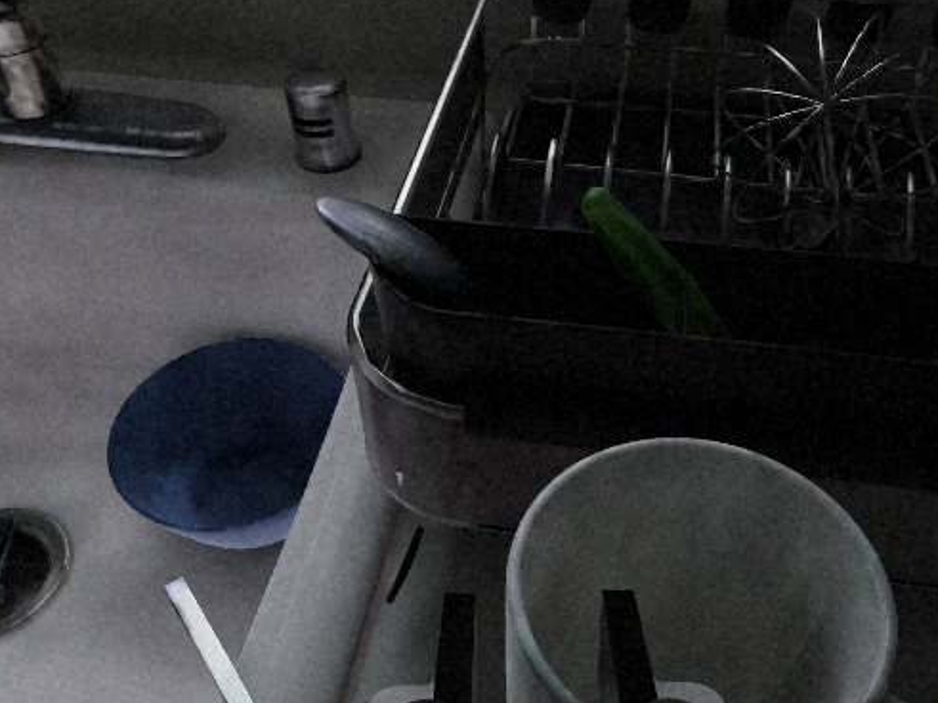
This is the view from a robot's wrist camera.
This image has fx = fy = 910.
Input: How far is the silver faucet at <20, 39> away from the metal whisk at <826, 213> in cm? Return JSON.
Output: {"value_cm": 50.2}
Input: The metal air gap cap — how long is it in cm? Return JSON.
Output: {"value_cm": 6.6}
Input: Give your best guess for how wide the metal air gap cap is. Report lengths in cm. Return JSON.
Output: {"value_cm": 3.8}
